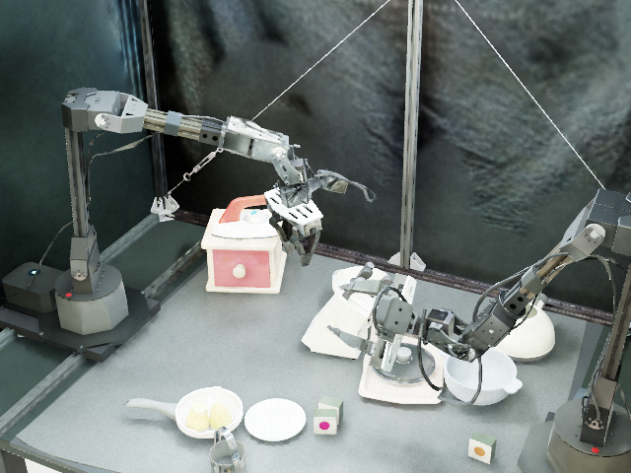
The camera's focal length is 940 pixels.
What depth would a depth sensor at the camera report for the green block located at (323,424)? roughly 154 cm
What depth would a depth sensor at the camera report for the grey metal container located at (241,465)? roughly 146 cm
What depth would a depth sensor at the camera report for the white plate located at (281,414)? roughly 159 cm
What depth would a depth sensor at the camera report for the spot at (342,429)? roughly 156 cm
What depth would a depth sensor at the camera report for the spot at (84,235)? roughly 168 cm
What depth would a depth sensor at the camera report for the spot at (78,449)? roughly 153 cm
